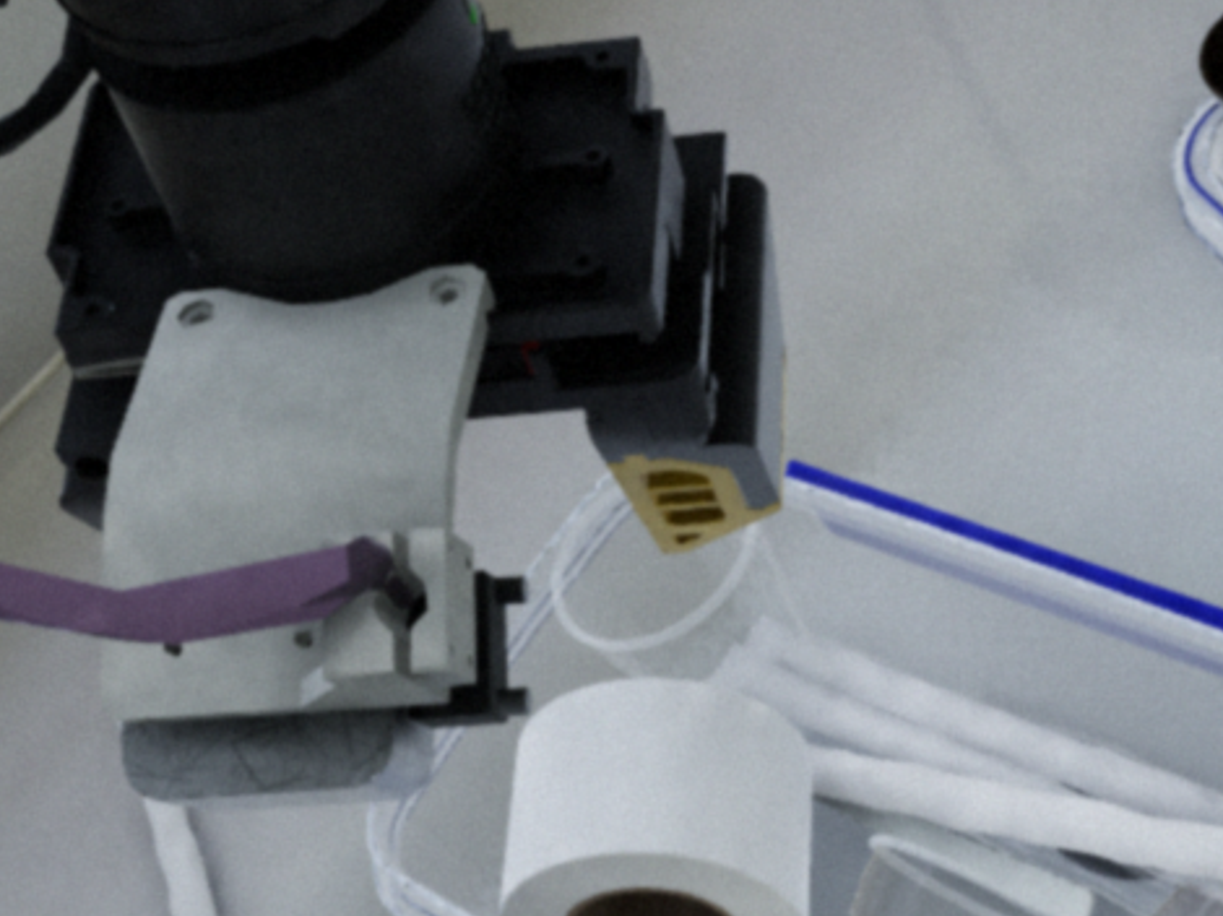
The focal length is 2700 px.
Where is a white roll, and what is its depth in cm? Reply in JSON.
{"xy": [667, 888], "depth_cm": 54.5}
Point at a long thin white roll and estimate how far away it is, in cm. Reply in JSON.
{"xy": [883, 779], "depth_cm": 57.7}
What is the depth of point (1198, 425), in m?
0.625
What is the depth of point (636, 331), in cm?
42.9
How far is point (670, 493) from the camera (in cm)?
46.9
